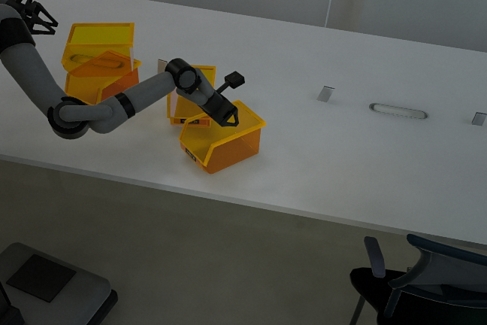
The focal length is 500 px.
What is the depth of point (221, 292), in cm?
212.5
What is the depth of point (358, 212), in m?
1.483
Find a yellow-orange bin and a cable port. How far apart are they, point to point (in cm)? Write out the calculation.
Yellow-orange bin: at (85, 41), depth ≈ 172.7 cm
Cable port: at (402, 112), depth ≈ 188.7 cm
Difference across the image ≈ 115.2 cm
Depth difference = 188.7 − 172.7 = 16.0 cm
Distance = √(difference across the image² + depth difference²) = √(115.2² + 16.0²) = 116.3 cm
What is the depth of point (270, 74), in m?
2.020
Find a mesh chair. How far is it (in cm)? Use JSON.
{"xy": [465, 285], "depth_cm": 140.3}
